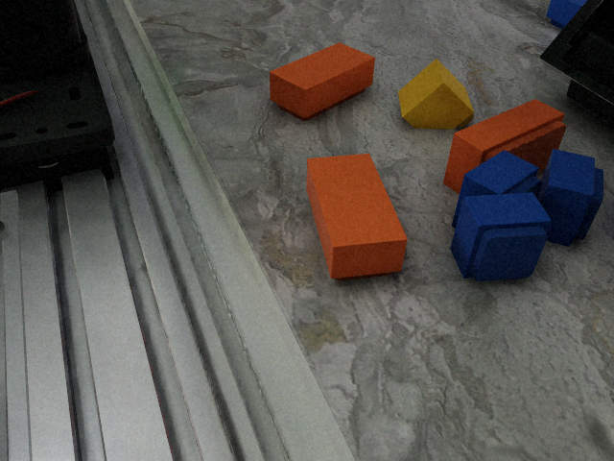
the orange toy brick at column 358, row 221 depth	0.242 metres
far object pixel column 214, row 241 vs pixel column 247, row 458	Pixel column 214, row 241
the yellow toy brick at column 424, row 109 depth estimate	0.336 metres
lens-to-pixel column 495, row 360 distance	0.219 metres
